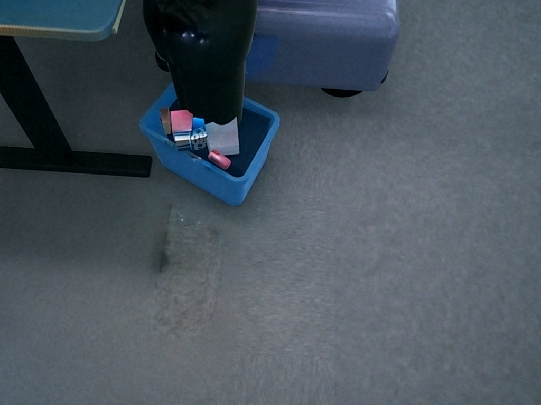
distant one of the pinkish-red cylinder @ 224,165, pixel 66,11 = the pinkish-red cylinder @ 224,165
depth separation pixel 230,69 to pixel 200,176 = 0.2 metres
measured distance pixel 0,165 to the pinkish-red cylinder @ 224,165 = 0.7 metres
